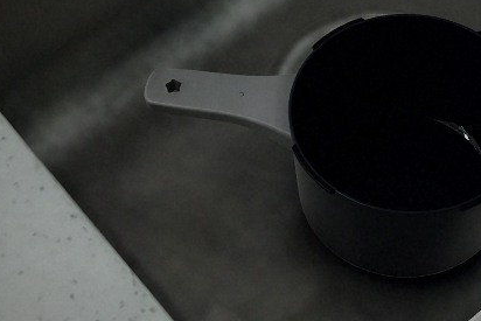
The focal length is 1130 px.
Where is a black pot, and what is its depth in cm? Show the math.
Position in the image: (397, 200)
Endpoints: (298, 193), (437, 17)
Size in pixels = √((437 − 298)² + (193 − 17)²) = 224 px
Real size ≈ 11.1 cm
Depth = focal length × real size / size in pixels = 1130 × 11.1 / 224 = 56.0 cm
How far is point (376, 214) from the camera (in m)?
0.50
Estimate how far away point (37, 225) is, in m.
0.42
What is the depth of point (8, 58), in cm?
57.5
